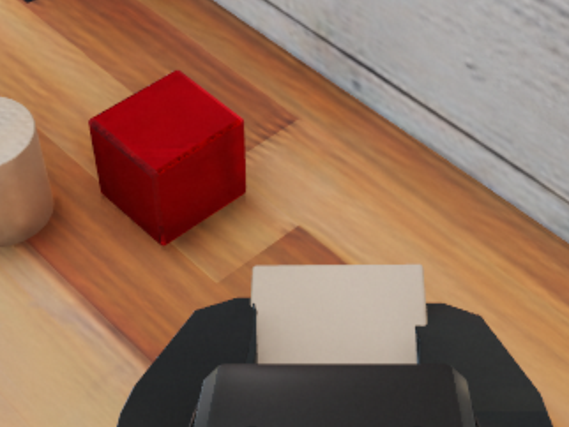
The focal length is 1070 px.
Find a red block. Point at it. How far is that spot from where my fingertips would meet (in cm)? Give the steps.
Where the fingertips would meet: pixel (335, 358), depth ≈ 18.8 cm
Red block: pixel (159, 161), depth ≈ 27.6 cm
Ahead = object depth - fingertip depth = 27.6 - 18.8 = 8.8 cm
Right of the fingertips ≈ -4.5 cm
Down from the fingertips ≈ -4.0 cm
Distance = √(ahead² + right² + down²) = √(8.8² + (-4.5)² + (-4.0)²) = 10.7 cm
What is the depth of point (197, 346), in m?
0.166
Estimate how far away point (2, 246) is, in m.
0.292
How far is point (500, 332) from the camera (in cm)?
27.9
